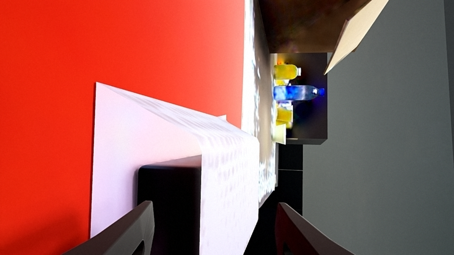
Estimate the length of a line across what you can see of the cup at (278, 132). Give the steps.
Real span ≈ 6.7 cm
Edge pixels: (278, 125), (278, 142)
Apparent span = 142 - 125 = 17 px
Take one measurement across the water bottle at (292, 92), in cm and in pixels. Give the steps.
Real span ≈ 20.4 cm
Edge pixels: (273, 93), (324, 92)
Apparent span = √((324 - 273)² + (93 - 92)²) = 51 px
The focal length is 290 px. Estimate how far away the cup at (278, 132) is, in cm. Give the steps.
Distance from the camera = focal length × real span / apparent span = 290 × 6.7 / 17 = 114.3 cm
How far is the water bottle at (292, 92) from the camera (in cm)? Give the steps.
Distance from the camera = focal length × real span / apparent span = 290 × 20.4 / 51 = 116.0 cm
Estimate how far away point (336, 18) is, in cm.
71.3
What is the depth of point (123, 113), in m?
0.14
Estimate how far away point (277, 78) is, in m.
1.20
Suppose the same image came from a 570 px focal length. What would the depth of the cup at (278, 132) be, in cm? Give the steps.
Distance from the camera = focal length × real span / apparent span = 570 × 6.7 / 17 = 224.6 cm
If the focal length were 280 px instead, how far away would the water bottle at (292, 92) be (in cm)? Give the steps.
Distance from the camera = focal length × real span / apparent span = 280 × 20.4 / 51 = 112.0 cm
